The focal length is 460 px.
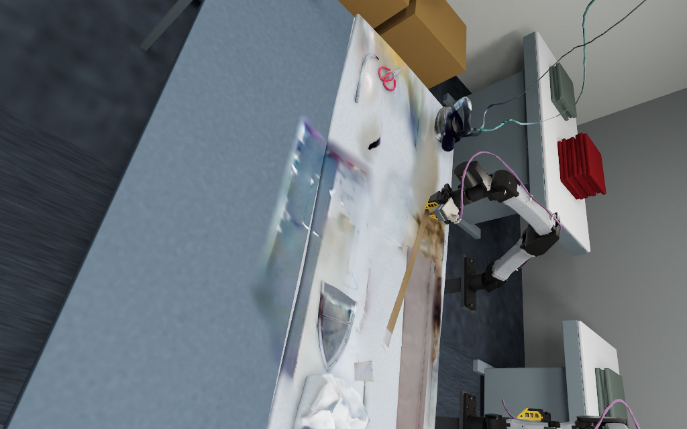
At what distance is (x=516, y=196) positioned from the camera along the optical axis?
52.22 inches

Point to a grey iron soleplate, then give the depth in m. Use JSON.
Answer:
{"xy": [335, 301], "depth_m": 1.244}

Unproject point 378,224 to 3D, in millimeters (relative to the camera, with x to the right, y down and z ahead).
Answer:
(112, 33, 1462)

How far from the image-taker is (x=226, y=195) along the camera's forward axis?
1080 millimetres

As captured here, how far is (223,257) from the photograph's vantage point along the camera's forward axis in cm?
103.5

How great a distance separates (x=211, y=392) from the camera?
941 mm

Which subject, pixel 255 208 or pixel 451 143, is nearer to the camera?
pixel 255 208

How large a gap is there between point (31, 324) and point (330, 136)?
1.069 metres

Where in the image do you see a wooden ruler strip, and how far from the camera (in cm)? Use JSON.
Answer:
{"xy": [386, 340], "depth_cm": 100.9}

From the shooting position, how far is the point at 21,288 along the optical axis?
4.575ft

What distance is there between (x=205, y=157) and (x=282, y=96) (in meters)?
0.340

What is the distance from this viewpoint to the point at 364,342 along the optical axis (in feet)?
4.229

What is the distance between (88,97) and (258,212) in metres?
0.995

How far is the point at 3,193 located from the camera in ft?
4.651

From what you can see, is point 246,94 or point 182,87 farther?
point 246,94

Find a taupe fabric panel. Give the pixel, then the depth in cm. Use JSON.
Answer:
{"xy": [412, 419], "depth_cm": 135.8}

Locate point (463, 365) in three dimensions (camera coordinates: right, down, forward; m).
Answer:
(0.796, 1.000, 3.037)

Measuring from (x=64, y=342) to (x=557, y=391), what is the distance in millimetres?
2778

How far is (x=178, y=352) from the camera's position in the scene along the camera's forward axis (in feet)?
2.989

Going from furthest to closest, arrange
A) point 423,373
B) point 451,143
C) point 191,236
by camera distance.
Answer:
point 451,143
point 423,373
point 191,236

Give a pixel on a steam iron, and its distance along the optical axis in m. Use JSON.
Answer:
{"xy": [449, 118], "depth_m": 1.857}
